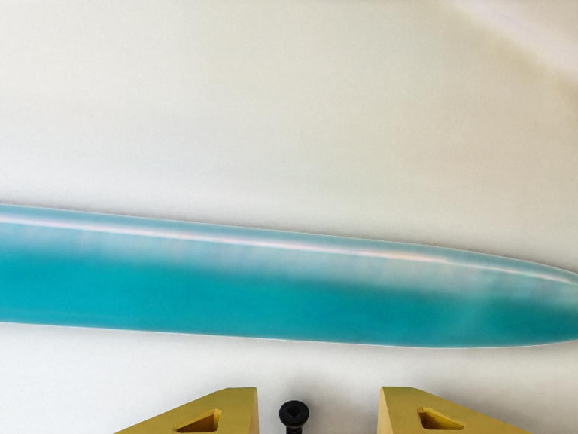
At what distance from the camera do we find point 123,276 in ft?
0.28

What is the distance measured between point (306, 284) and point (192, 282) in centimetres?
1.4

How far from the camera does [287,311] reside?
3.44 inches

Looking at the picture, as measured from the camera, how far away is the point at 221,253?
0.281ft

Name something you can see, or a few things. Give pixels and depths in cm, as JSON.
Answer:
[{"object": "black screw", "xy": [296, 409], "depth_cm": 10.4}, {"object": "teal toothbrush", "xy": [116, 280], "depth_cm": 8.4}]

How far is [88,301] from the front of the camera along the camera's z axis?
85 millimetres

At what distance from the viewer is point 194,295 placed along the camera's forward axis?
0.09m

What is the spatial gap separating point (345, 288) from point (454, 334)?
0.02 meters

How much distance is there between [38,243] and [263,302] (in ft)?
0.09

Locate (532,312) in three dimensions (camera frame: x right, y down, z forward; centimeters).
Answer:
(3.3, 1.3, 9.1)

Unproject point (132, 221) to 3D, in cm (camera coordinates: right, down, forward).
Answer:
(-1.9, 0.1, 8.7)

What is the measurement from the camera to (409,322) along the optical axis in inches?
3.50

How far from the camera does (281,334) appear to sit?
0.09 meters

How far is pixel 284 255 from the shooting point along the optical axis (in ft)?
0.28
